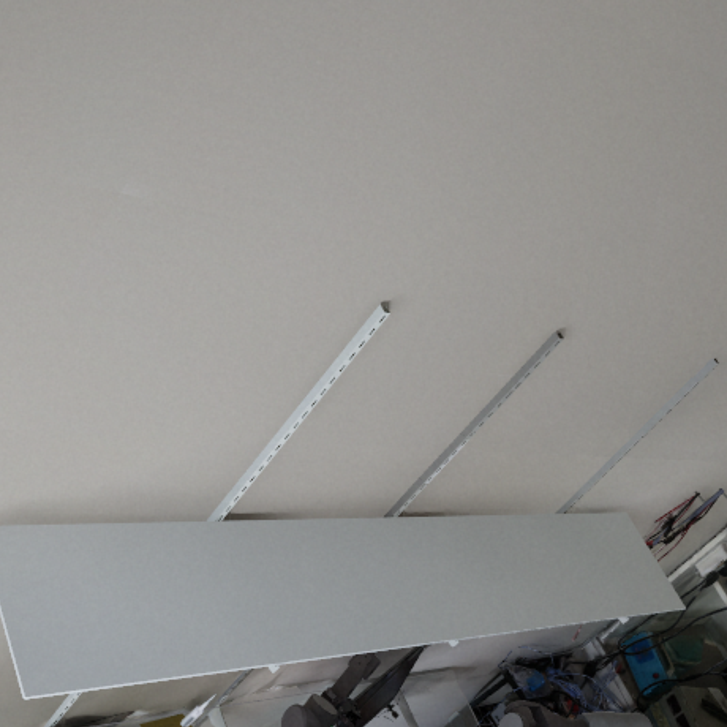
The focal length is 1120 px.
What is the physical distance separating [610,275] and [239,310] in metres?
0.626

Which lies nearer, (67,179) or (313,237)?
(67,179)

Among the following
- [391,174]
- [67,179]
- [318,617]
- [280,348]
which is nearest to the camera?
[67,179]

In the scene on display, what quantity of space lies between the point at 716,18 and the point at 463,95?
349mm

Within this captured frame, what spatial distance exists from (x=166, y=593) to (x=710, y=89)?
3.344 feet

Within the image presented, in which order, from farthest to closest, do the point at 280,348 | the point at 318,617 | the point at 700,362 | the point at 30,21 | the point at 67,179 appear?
the point at 700,362 → the point at 318,617 → the point at 280,348 → the point at 67,179 → the point at 30,21

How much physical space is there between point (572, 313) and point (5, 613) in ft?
3.084

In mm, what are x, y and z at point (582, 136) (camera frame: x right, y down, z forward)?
(282, -292, 1436)

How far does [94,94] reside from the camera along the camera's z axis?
1.081 meters

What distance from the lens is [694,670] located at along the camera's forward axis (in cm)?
334.2

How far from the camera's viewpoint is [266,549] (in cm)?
177.4

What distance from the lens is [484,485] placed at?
6.944 feet

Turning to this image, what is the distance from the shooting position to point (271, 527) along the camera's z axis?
1.815m

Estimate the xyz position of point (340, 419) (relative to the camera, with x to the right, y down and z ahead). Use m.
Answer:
(-0.035, 0.086, 1.717)

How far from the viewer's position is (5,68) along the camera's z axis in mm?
1022

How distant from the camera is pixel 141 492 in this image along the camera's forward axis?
164.0 cm

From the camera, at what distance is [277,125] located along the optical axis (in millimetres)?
1207

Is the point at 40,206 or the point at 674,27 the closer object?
the point at 40,206

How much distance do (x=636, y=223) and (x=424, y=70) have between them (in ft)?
1.780

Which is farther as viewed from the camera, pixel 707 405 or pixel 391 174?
pixel 707 405

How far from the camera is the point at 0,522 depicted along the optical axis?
155.1 centimetres

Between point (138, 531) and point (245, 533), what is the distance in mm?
190

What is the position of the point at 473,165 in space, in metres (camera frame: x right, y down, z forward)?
(0.137, -0.246, 1.389)
